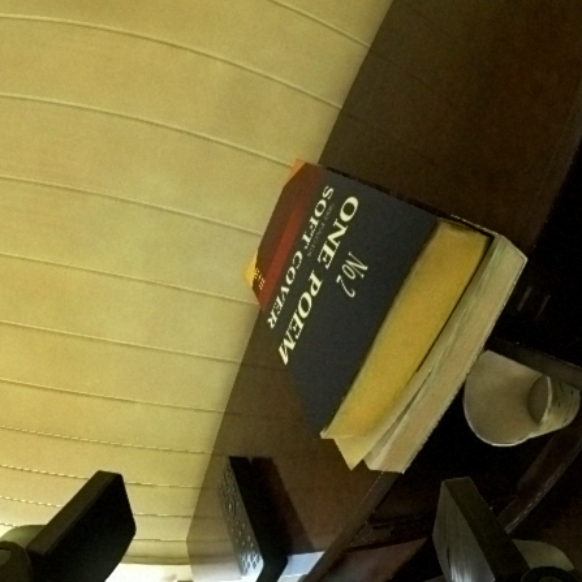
Question: Report the depth value at the remote control at pixel x=254, y=555. Report lengths in mm.
Answer: It's 254mm away.

Question: Please report the distance between the lens and pixel x=508, y=34. Report lengths in mm.
Answer: The camera is 176mm from pixel x=508, y=34.

Question: Which of these two is further from the camera: pixel x=423, y=47, pixel x=111, y=533?
Answer: That's pixel x=423, y=47.

Question: Which of pixel x=369, y=504 and pixel x=177, y=458 is at the greater distance from the camera?
Answer: Pixel x=177, y=458, by depth.

